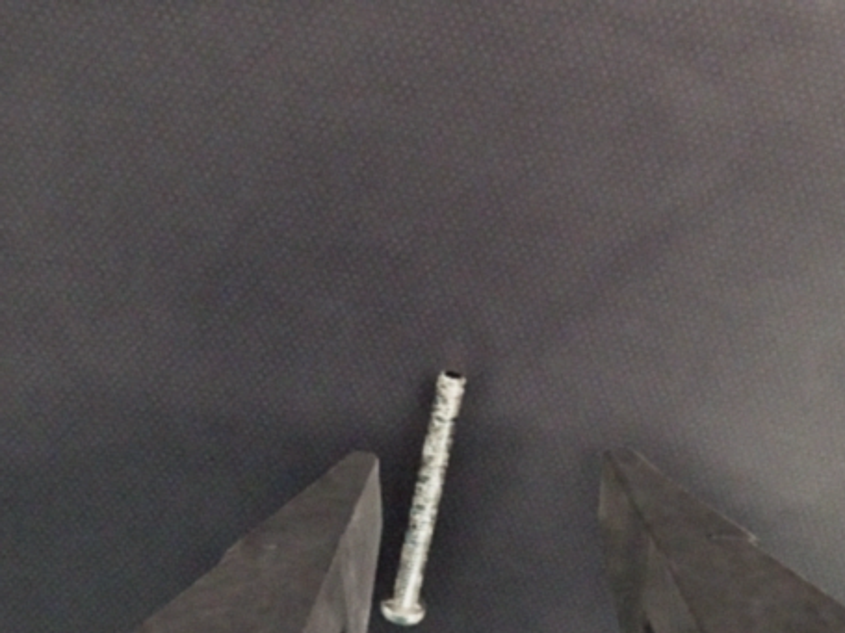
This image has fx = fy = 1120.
What lateral correction lines the TCP up with the silver screw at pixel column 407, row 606, in millimetres?

12 mm left

Give the sideways, vertical and forward/back distances from the fingertips to the spot at pixel column 329, row 392. In millimetres, please.

23 mm left, 7 mm up, 20 mm forward

Along the gripper's pointing direction, how far is the fingertip plane from the silver screw, in millimetres?

14 mm

If the end effector should aim straight at the spot at pixel column 259, row 214, what in-plane move is needed, in millimetres?

31 mm left, 35 mm up

Report fingertip-to-spot at pixel column 4, row 169 range. In millimetres, please.

79 mm

What is the remaining forward travel for the fingers to reach the spot at pixel column 259, row 214, in millimetres?

20 mm

